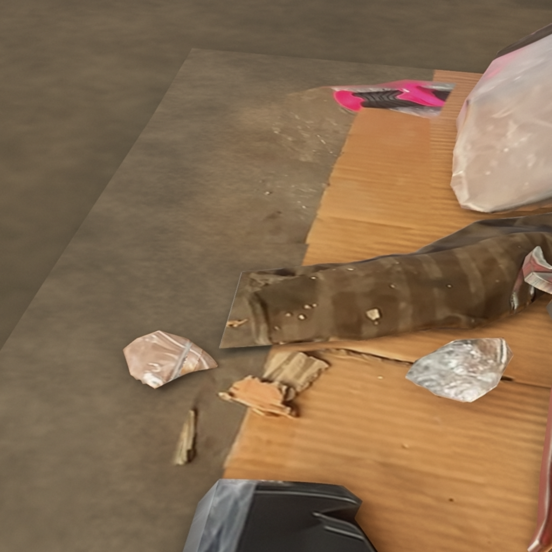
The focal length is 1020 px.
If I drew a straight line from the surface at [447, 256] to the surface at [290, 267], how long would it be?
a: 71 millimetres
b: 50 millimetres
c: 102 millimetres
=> c: 102 millimetres
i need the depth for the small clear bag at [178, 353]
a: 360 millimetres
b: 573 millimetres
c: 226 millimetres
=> b: 573 millimetres
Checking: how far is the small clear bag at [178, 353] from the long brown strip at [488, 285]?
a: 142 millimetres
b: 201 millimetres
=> b: 201 millimetres
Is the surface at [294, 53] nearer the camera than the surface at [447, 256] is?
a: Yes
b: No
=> b: No
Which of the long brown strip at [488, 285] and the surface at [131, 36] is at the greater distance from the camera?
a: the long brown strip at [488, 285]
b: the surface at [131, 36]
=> b: the surface at [131, 36]
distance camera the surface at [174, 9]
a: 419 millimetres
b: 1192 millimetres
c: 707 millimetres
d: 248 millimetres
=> b: 1192 millimetres
